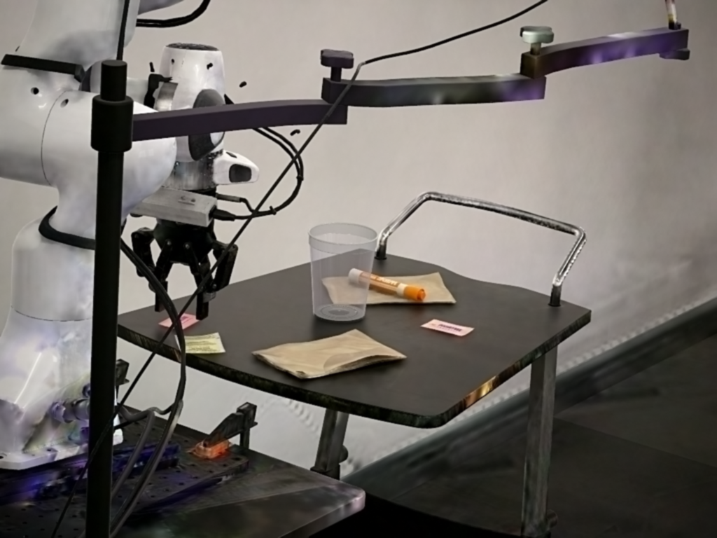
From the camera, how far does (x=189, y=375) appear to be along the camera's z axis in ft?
16.10

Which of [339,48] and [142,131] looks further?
[339,48]

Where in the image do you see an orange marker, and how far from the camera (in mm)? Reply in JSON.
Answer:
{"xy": [395, 287], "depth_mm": 3742}

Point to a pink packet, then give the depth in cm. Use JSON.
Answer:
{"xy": [443, 325], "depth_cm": 364.1}

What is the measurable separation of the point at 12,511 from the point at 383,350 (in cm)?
65.8

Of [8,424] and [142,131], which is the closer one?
[142,131]

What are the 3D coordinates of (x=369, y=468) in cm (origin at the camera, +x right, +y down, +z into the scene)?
(2.1, 39.1, 548.3)

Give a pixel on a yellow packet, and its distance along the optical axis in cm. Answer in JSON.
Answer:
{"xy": [211, 346], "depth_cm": 351.6}

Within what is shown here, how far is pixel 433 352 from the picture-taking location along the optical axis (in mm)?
3550

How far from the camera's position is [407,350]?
11.654 feet

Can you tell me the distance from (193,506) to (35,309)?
0.922 feet

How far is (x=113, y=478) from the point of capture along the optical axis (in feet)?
10.29

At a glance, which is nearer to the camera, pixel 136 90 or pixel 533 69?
pixel 533 69

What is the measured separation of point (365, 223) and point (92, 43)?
2.26 metres

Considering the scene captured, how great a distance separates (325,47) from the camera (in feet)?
16.45

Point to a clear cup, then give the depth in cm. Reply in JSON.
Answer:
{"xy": [342, 249], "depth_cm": 359.3}

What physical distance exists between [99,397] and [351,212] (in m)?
2.47

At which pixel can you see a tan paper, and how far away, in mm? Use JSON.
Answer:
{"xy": [370, 354], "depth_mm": 3510}

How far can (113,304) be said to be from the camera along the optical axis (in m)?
2.74

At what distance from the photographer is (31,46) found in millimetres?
3038

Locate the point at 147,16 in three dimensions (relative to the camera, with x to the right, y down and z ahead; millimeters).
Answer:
(-344, -412, 4564)

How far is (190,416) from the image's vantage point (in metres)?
4.94
